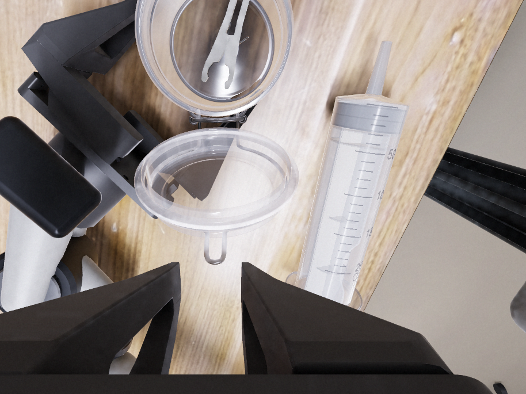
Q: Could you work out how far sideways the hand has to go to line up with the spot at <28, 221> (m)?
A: left 0.112 m
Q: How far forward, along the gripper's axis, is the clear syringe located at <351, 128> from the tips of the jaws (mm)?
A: around 116 mm
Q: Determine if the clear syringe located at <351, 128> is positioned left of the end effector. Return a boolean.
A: false
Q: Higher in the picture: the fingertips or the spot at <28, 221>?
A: the spot at <28, 221>
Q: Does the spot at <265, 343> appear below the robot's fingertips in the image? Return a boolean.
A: true
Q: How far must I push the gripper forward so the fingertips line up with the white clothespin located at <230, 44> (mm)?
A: around 139 mm
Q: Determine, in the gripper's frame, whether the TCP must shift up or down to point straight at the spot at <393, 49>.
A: up
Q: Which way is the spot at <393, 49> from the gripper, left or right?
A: right
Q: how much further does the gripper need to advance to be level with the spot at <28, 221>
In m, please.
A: around 0.073 m
